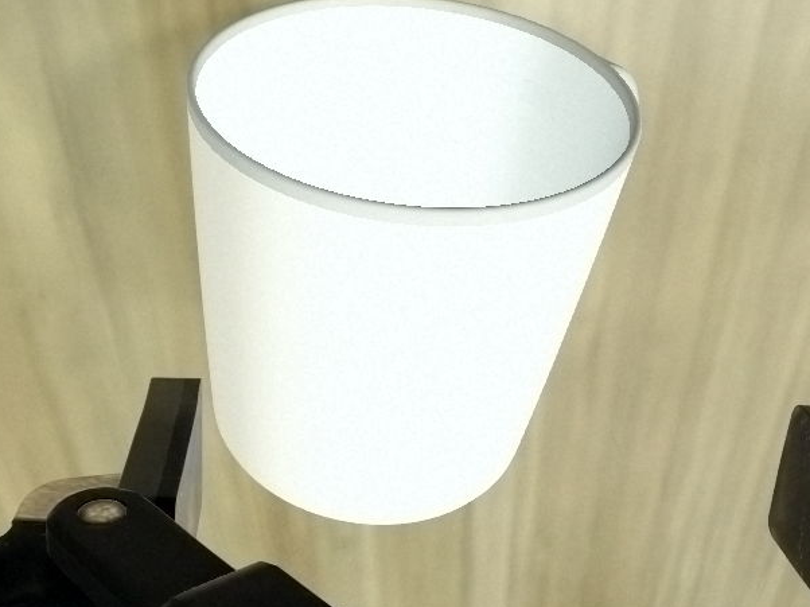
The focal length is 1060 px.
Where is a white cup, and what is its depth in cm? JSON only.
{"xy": [350, 377], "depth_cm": 16.9}
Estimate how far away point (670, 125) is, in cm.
22.9
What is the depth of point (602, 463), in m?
0.302
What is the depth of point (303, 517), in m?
0.300
